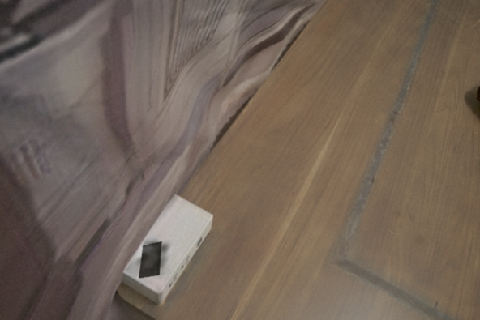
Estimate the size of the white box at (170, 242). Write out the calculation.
Real size ~ 14.3 cm
Edge pixels: (138, 291), (196, 205)
Apparent size = sqrt((196 - 138)**2 + (291 - 205)**2) = 104 px
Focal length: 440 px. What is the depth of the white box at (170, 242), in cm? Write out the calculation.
Depth = focal length * real size / apparent size = 440 * 14.3 / 104 = 60.5 cm
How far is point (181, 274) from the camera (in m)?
0.636
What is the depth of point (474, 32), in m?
1.171
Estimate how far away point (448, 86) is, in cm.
101.0
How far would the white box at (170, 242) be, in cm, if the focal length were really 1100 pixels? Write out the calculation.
Depth = focal length * real size / apparent size = 1100 * 14.3 / 104 = 151.2 cm
